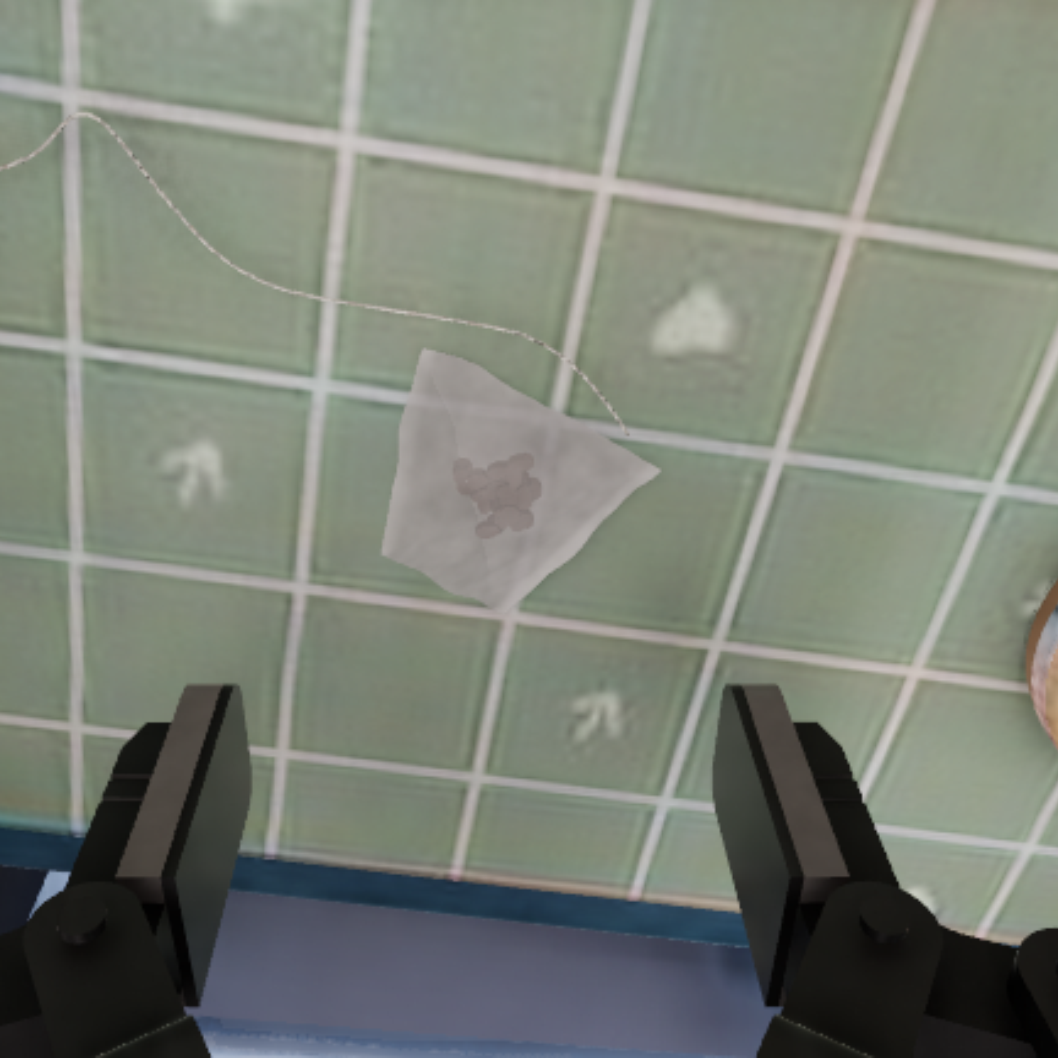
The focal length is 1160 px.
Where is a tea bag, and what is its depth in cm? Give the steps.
Location: (464, 471)
Endpoints: (443, 587), (543, 406)
Size in the image = sqrt((543 - 443)**2 + (587 - 406)**2) = 207 px
True size ~ 4.3 cm
Distance from the camera = focal length * true size / size in the image = 1160 * 4.3 / 207 = 24.1 cm
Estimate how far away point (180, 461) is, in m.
0.247
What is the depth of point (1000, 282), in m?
0.227
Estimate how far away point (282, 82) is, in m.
0.209
